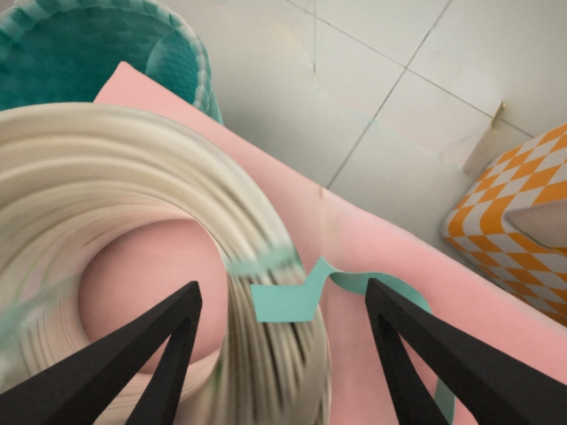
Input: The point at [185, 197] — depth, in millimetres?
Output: 93
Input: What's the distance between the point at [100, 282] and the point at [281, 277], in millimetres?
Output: 132
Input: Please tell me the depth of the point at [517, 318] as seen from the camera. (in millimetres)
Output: 148
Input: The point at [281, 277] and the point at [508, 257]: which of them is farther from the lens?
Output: point at [508, 257]
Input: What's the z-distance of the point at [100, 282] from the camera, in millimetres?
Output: 151
